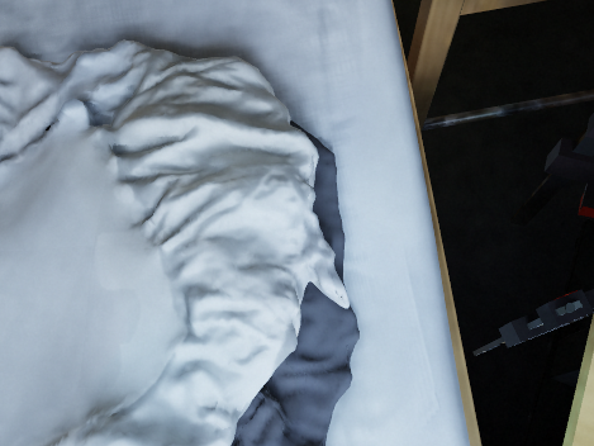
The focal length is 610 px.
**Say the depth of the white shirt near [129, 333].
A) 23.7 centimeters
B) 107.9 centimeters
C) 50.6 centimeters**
C

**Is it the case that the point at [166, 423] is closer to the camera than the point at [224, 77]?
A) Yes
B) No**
A

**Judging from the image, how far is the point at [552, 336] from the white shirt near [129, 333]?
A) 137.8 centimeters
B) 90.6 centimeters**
B

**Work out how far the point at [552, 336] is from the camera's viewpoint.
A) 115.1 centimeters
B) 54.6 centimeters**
A

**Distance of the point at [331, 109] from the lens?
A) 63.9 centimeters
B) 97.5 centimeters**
A

